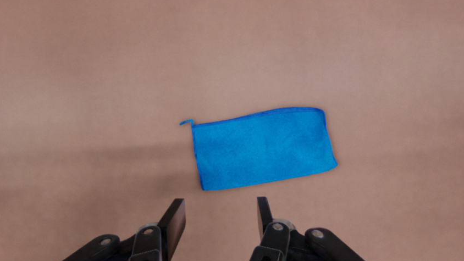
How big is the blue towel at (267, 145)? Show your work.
Physical size ≈ 29.2 cm
Opposite edges: (194, 156), (329, 137)
Apparent size = sqrt((329 - 194)^2 + (156 - 137)^2) = 136 px
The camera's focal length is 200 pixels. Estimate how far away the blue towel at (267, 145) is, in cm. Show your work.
Distance from the camera = focal length * physical size / apparent size = 200 * 29.2 / 136 = 42.9 cm
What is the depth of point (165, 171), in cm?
44.6
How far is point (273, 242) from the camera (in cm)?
9.1
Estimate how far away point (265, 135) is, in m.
0.432
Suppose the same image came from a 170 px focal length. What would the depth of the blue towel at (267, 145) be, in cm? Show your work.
Distance from the camera = focal length * physical size / apparent size = 170 * 29.2 / 136 = 36.5 cm
